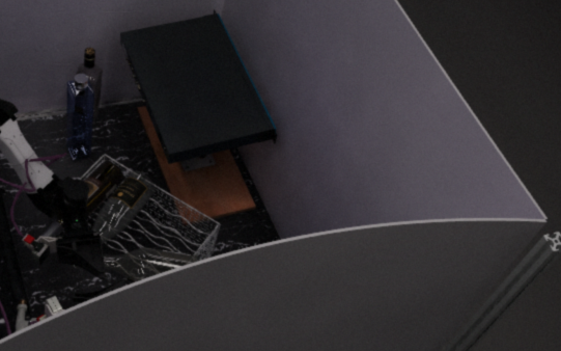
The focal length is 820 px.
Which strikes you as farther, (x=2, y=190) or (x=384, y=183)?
(x=2, y=190)

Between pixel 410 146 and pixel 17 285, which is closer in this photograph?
pixel 410 146

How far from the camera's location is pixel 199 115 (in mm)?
2099

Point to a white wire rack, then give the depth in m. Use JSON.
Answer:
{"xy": [216, 232], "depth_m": 2.114}

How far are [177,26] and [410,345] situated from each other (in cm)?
113.9

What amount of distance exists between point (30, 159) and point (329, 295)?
857 millimetres

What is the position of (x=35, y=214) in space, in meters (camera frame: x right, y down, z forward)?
(-0.661, 0.105, 2.177)

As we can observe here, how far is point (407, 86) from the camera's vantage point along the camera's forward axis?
156.8cm

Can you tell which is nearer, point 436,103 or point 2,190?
point 436,103

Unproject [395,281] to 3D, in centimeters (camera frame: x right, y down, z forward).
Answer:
(19.3, 17.9, 138.9)

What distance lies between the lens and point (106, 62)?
2.41m

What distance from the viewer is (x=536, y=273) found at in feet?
4.39

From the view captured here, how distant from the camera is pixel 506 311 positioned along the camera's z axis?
4.756ft

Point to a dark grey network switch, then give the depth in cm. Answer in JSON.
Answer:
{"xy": [196, 64], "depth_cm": 220.0}

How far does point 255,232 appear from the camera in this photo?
7.537ft

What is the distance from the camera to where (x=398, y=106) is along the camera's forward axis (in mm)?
1606

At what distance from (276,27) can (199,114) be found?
0.971 ft

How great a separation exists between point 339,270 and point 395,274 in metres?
0.11

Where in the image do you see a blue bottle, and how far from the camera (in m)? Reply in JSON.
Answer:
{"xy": [78, 103], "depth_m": 2.116}

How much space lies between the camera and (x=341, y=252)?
1272mm
